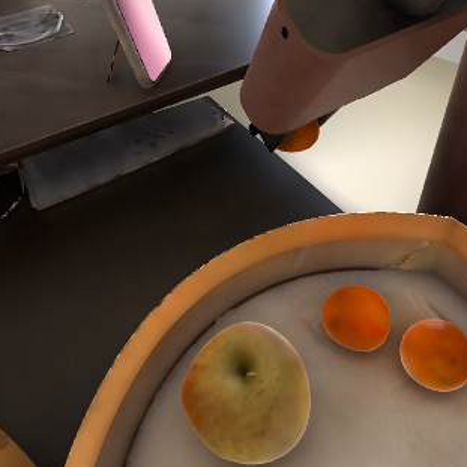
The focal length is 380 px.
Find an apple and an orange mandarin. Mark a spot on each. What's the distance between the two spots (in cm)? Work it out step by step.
Apple: at (262, 400), depth: about 19.7 cm
Orange mandarin: at (439, 361), depth: about 22.9 cm
Gap in the image plane: about 11.0 cm
Depth gap = 22.9 - 19.7 = 3.2 cm
Total distance = sqrt(gap in the image plane^2 + depth gap^2) = sqrt(11.0^2 + 3.2^2) = 11.5 cm
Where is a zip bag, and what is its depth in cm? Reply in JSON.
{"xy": [15, 33], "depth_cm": 57.1}
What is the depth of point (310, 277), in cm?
32.3
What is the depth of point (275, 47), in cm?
18.0
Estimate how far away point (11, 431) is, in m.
0.28
